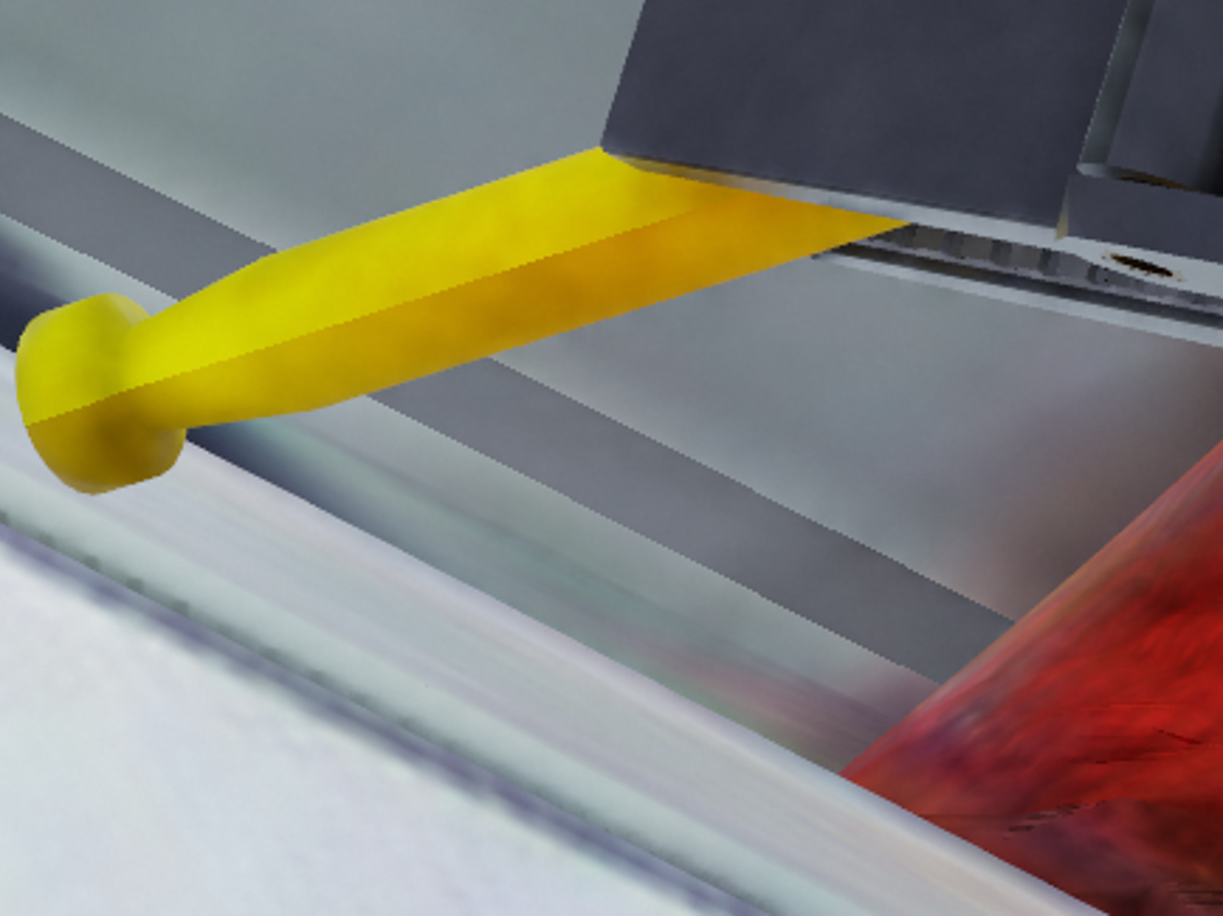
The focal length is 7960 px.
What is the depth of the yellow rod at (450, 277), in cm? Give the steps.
Actual size ≈ 1.2 cm
Edge pixels: (425, 202), (478, 360)
Size in pixels = sqrt((478 - 425)^2 + (360 - 202)^2) = 167 px
Depth = focal length * actual size / size in pixels = 7960 * 1.2 / 167 = 57.2 cm
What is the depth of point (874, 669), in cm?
136.7
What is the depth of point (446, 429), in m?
1.379
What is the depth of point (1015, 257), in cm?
54.0
